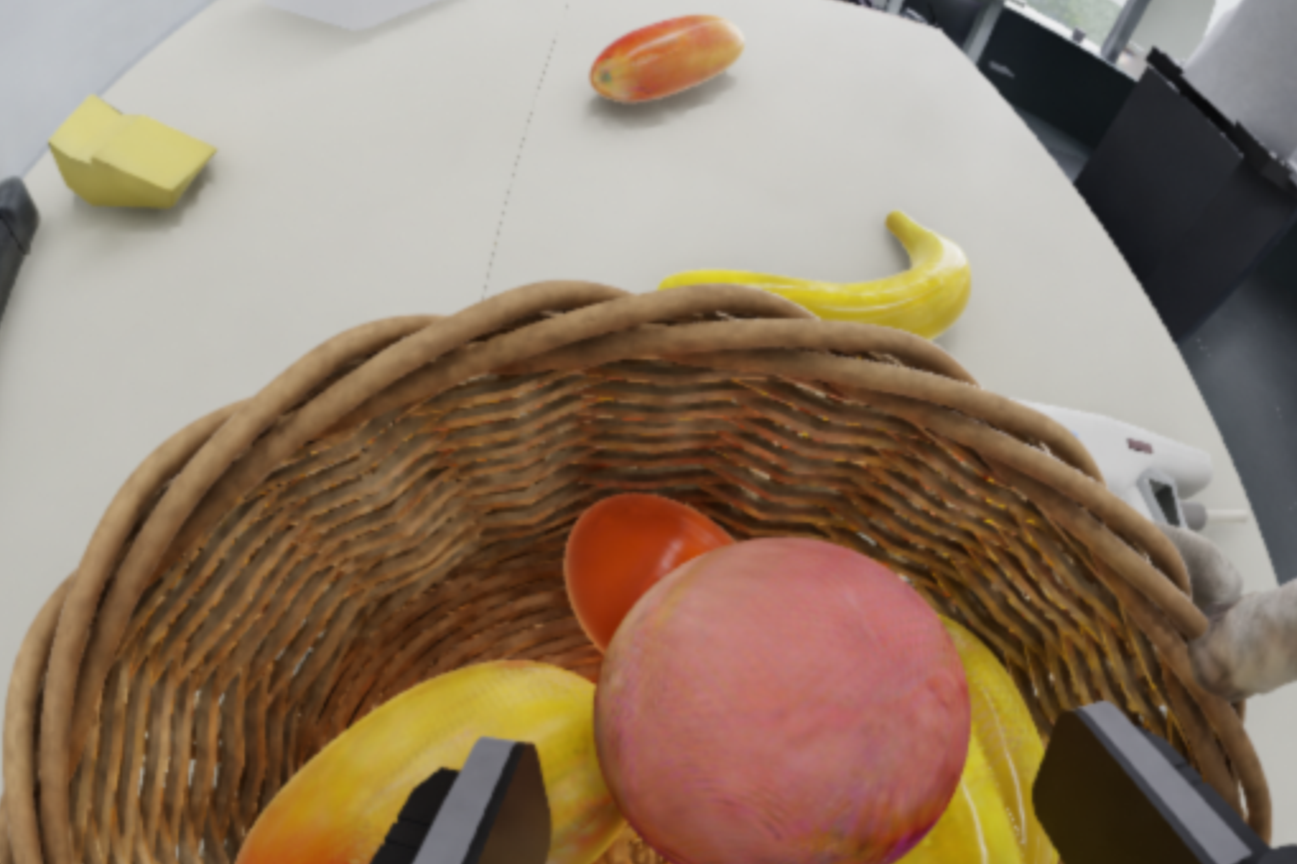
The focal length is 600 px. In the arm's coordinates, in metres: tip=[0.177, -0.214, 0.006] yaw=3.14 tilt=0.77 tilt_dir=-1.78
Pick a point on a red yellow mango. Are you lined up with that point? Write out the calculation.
Red yellow mango: pixel (676, 54)
Where the gripper would land if it went straight down: (736, 776)
Gap right in the picture ≈ -0.023 m
Gap up in the picture ≈ 0.318 m
Picture right, in the arm's axes = (cos(yaw), sin(yaw)) = (cos(3.14), sin(3.14)) = (-1.000, 0.002)
Picture up, in the arm's axes = (-sin(yaw), cos(yaw)) = (-0.002, -1.000)
Move = gap right × picture right + gap up × picture up = -0.023 × (-1.000, 0.002) + 0.318 × (-0.002, -1.000) = (0.022, -0.318) m
Target = tip + move = (0.177, -0.214) + (0.022, -0.318) = (0.199, -0.532) m
Length of the move = √(0.022² + (-0.318)²) = 0.319 m
Lined up (within 0.02 m)? 0.319 ≥ 0.02, so no
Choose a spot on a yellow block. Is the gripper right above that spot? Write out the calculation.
Yellow block: pixel (123, 146)
Where the gripper would land if it went straight down: (736, 776)
Gap right in the picture ≈ -0.300 m
Gap up in the picture ≈ 0.200 m
Picture right, in the arm's axes = (cos(yaw), sin(yaw)) = (cos(3.14), sin(3.14)) = (-1.000, 0.002)
Picture up, in the arm's axes = (-sin(yaw), cos(yaw)) = (-0.002, -1.000)
Move = gap right × picture right + gap up × picture up = -0.300 × (-1.000, 0.002) + 0.200 × (-0.002, -1.000) = (0.300, -0.201) m
Target = tip + move = (0.177, -0.214) + (0.300, -0.201) = (0.477, -0.415) m
Length of the move = √(0.300² + (-0.201)²) = 0.361 m
Lined up (within 0.02 m)? 0.361 ≥ 0.02, so no
